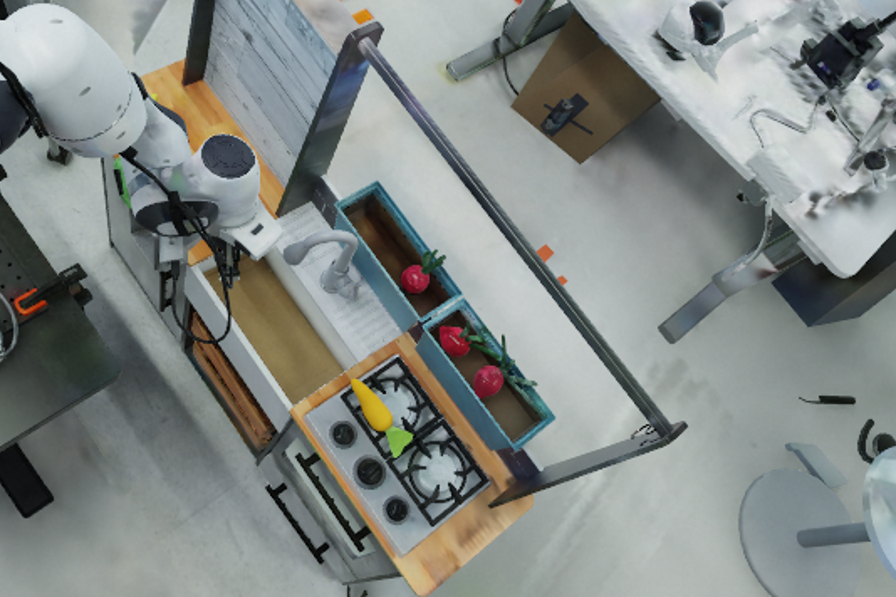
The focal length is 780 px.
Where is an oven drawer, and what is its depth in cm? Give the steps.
Position in the image: (311, 525)
Opposite edges: (262, 461), (344, 581)
Size in pixels = sqrt((344 - 262)**2 + (581 - 461)**2) = 145 px
True size ~ 33.1 cm
Distance from the camera = focal length * true size / size in pixels = 780 * 33.1 / 145 = 178.1 cm
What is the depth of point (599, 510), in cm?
209.2
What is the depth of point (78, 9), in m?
2.234
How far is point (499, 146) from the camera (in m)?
2.460
